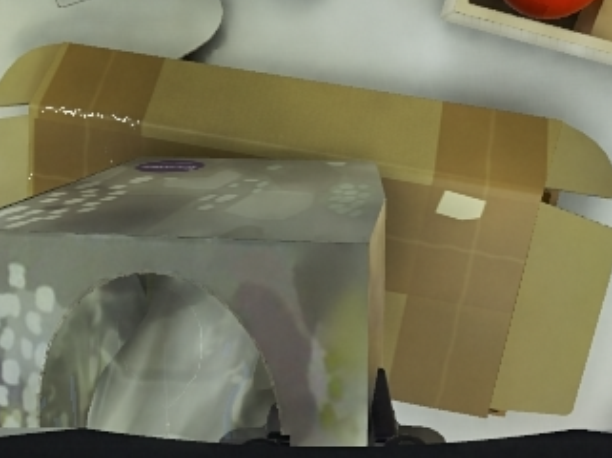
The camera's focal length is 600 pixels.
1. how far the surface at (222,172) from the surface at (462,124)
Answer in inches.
5
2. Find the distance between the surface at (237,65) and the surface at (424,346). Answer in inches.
7
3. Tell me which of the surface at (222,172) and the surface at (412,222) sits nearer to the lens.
surface at (222,172)
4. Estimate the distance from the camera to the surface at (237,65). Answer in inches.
13
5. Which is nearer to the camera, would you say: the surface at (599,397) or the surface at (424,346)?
surface at (424,346)
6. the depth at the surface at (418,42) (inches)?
12
